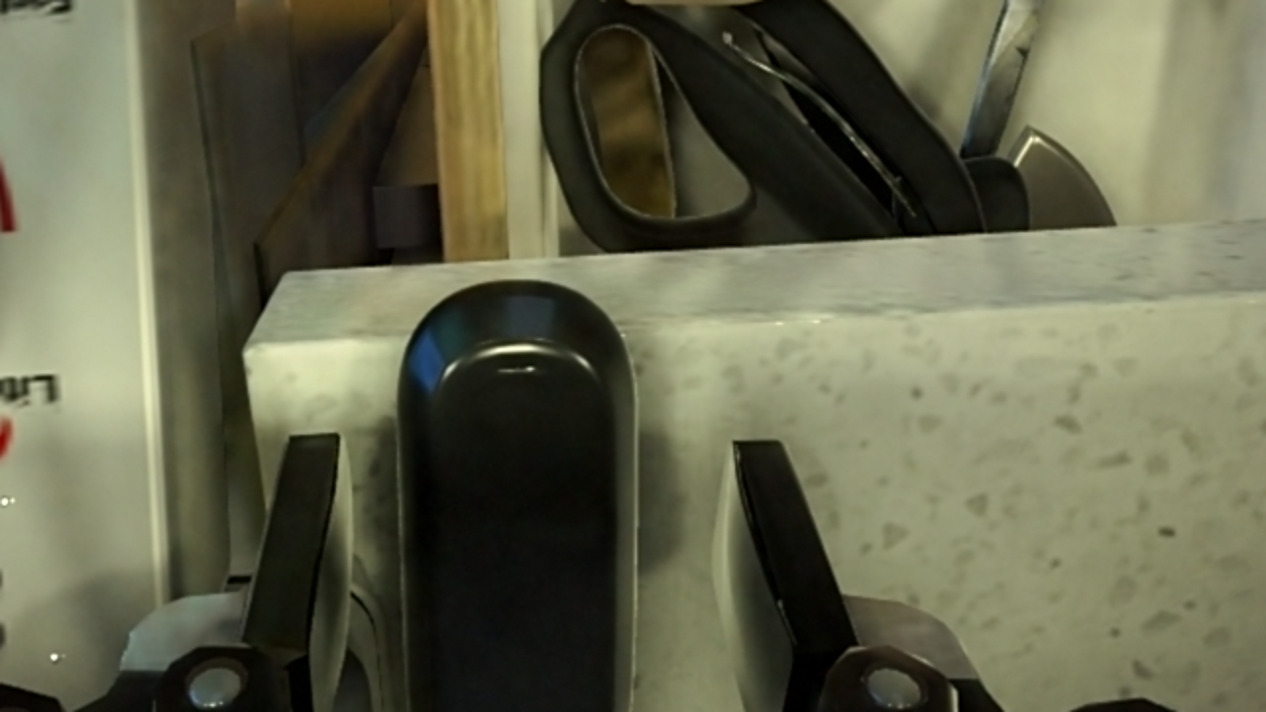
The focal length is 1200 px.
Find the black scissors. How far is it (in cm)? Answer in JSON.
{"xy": [801, 191], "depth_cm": 26.1}
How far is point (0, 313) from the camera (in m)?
0.14
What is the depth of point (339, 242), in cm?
28.7
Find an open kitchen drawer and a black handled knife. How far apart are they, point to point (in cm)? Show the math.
Open kitchen drawer: pixel (462, 77), depth ≈ 21.4 cm
Black handled knife: pixel (484, 652), depth ≈ 15.5 cm
Offset in the image plane ≈ 8.9 cm
Depth offset = 21.4 - 15.5 = 5.9 cm
Distance = sqrt(offset in the image plane^2 + depth offset^2) = sqrt(8.9^2 + 5.9^2) = 10.7 cm
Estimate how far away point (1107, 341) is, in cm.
15.9
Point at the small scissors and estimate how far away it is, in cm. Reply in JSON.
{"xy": [1011, 56], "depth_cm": 27.7}
